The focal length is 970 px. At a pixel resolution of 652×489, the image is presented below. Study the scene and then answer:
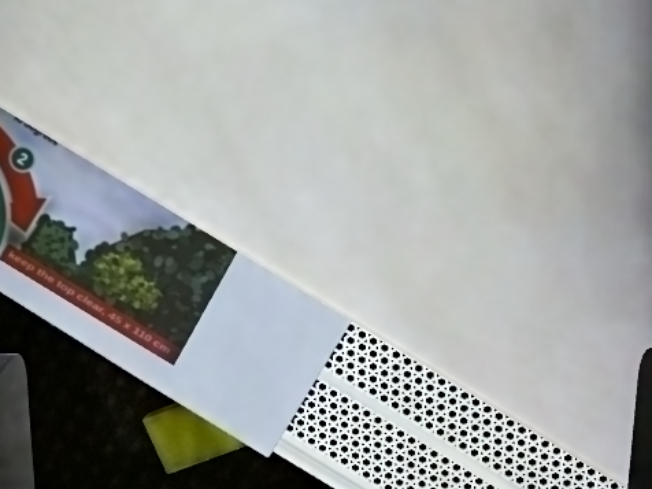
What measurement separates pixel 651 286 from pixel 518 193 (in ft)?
0.103

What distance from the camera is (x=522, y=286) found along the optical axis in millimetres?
194

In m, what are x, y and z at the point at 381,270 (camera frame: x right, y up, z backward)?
(0.011, -0.005, -0.197)

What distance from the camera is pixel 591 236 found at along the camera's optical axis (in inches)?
7.50

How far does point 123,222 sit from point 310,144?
19.9 centimetres

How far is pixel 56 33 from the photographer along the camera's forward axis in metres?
0.199

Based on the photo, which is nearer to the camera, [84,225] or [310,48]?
[310,48]

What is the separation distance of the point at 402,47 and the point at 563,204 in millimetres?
44

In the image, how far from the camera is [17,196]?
1.258ft

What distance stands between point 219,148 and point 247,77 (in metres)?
0.015

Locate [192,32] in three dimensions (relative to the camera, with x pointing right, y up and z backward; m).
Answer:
(-0.027, 0.043, -0.195)

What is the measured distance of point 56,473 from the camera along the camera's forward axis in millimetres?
1081

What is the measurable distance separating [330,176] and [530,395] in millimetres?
60

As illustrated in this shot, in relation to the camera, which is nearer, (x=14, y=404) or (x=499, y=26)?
(x=14, y=404)

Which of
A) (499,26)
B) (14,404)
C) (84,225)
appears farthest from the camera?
(84,225)

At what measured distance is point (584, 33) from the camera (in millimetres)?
185

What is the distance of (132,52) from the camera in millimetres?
197

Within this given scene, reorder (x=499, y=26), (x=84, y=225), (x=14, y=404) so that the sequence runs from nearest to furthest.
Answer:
1. (x=14, y=404)
2. (x=499, y=26)
3. (x=84, y=225)

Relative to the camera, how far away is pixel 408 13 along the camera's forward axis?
0.619ft

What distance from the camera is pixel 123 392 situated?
3.455 feet

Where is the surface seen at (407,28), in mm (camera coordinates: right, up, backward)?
(16, 42, -189)

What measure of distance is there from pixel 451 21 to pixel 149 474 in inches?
37.52
